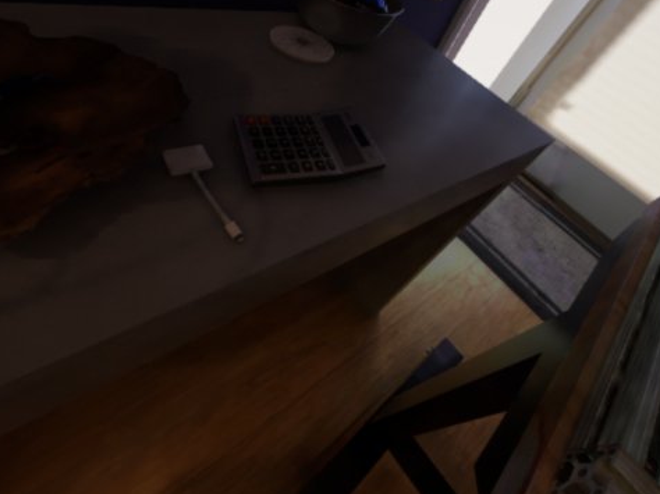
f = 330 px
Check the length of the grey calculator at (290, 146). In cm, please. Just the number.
14.4
